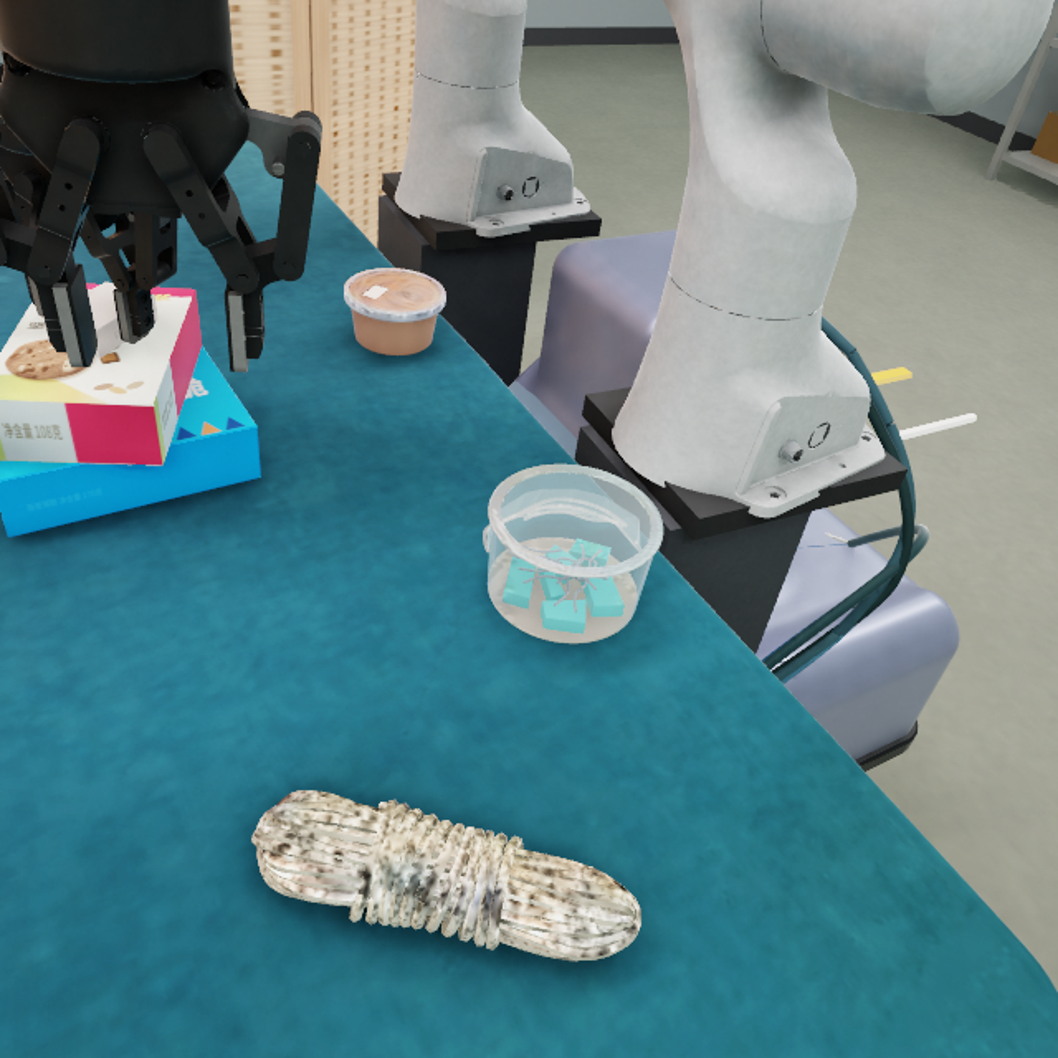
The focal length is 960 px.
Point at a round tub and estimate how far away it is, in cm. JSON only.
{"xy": [409, 343], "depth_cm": 83.5}
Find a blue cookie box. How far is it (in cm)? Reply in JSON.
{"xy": [222, 447], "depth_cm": 65.5}
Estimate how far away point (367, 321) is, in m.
0.821
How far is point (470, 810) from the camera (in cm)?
49.8
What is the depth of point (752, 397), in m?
0.664
